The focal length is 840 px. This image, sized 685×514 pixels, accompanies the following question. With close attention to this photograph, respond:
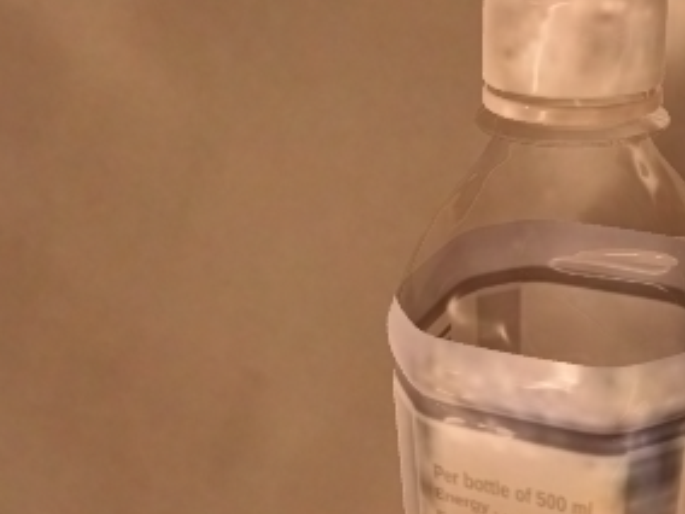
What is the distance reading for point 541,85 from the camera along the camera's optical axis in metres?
0.128

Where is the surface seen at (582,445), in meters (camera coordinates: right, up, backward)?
(0.040, -0.031, -0.133)

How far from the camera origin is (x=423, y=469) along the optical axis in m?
0.155

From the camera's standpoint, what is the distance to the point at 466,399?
0.462 ft

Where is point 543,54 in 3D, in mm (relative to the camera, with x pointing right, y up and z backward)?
(31, 31, -126)

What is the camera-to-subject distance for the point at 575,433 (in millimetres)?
133

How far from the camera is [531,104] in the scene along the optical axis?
0.131 metres

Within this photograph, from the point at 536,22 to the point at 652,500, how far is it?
0.269ft

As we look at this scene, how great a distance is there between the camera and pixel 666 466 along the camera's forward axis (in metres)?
0.134

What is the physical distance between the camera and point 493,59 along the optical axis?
135 millimetres

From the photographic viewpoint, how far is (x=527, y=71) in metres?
0.129

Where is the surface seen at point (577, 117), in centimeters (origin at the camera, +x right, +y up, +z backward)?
(3.7, 2.2, -12.8)

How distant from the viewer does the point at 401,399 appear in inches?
6.21
